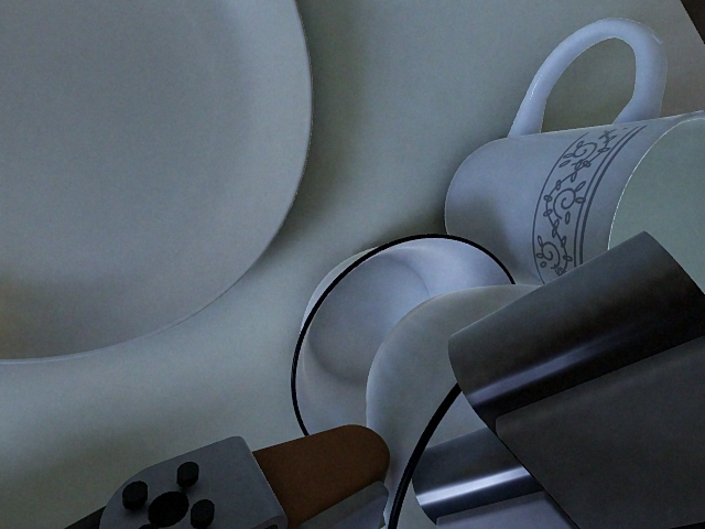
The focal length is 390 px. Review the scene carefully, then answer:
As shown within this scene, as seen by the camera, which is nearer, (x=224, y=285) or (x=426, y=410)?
(x=426, y=410)

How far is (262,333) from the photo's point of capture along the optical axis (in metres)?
0.198

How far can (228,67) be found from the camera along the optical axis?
0.160 metres

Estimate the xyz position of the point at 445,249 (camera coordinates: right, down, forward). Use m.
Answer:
(0.041, -0.007, 0.170)

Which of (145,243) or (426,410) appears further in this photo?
(145,243)

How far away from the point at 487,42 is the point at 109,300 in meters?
0.222

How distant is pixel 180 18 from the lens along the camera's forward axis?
15.2cm

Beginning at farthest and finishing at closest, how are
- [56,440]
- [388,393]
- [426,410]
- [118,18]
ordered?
[56,440], [118,18], [388,393], [426,410]

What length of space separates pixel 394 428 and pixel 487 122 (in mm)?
182

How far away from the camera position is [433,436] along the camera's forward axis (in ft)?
0.494

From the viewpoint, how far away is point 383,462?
0.292 feet

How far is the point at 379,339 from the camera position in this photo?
0.709 ft

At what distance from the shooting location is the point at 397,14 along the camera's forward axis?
0.186 meters

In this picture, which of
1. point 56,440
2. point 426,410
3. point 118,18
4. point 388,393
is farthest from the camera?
point 56,440

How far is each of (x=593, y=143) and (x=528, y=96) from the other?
0.209ft

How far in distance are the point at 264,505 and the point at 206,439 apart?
15.2 cm

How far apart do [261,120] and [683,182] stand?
0.184 meters

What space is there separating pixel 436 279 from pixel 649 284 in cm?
16.9

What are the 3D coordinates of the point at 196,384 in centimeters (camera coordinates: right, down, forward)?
(-7.7, 5.9, 19.2)

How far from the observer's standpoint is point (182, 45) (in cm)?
15.4

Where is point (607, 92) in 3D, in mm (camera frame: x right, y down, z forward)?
(160, -108, 242)

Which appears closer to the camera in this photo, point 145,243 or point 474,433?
point 474,433

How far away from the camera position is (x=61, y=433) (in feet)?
0.574
